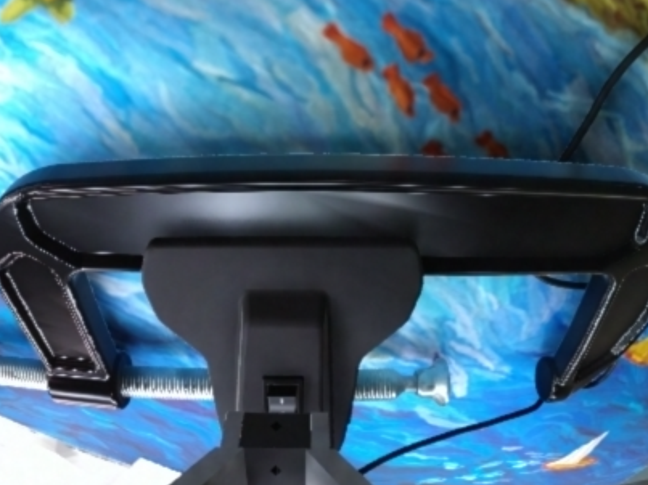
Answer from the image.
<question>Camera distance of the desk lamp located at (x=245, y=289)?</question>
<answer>16.4 centimeters</answer>
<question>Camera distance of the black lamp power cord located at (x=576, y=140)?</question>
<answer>17.5 centimeters</answer>
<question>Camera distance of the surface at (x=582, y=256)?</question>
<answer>17.8 centimeters</answer>
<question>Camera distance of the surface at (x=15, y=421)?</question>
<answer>28.7 centimeters</answer>
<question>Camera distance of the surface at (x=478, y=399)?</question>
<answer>27.6 centimeters</answer>
